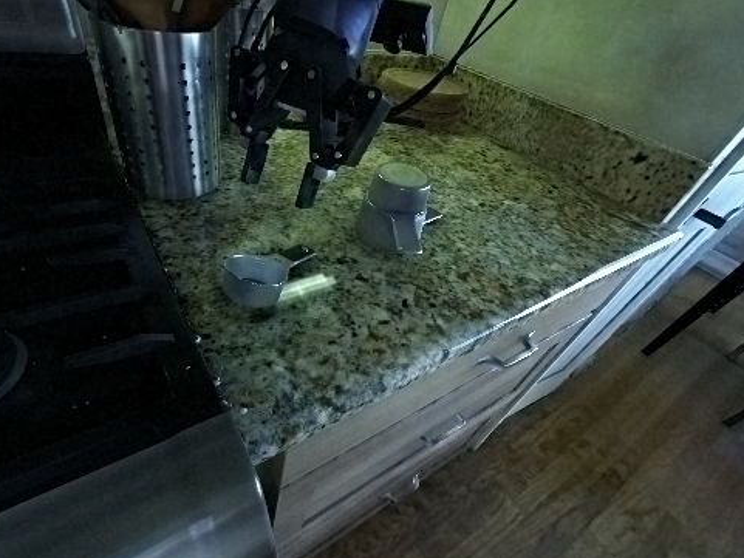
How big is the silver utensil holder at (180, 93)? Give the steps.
Physical size: about 17.3 cm
Edges: (152, 30), (158, 197)
Size in pixels = sqrt((158 - 152)^2 + (197 - 30)^2) = 167 px
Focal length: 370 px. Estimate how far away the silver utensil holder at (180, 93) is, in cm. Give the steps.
Distance = focal length * physical size / size in pixels = 370 * 17.3 / 167 = 38.3 cm
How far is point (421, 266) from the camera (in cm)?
44.2
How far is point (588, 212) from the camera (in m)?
0.620
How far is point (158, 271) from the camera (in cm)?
34.2
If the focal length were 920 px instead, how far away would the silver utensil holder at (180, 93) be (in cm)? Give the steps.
Distance = focal length * physical size / size in pixels = 920 * 17.3 / 167 = 95.3 cm
